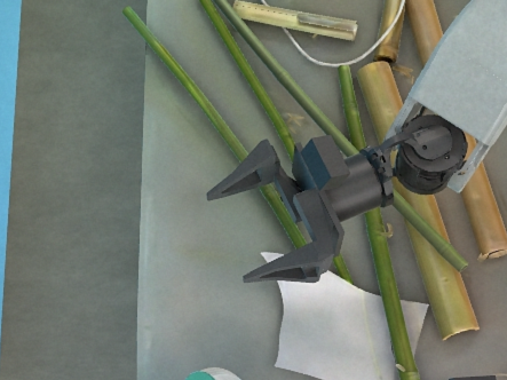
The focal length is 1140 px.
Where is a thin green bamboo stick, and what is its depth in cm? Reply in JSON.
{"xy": [295, 88], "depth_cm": 128.5}
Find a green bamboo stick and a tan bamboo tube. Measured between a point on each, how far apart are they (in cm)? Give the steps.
Green bamboo stick: pixel (132, 16), depth ≈ 134.9 cm
Tan bamboo tube: pixel (478, 196), depth ≈ 123.8 cm
Offset in the image plane ≈ 44.6 cm
Depth offset = 134.9 − 123.8 = 11.1 cm
Straight-line distance = √(offset in the image plane² + depth offset²) = √(44.6² + 11.1²) = 46.0 cm
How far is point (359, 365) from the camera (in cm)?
121.3
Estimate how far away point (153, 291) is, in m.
1.276
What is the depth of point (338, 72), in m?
1.308
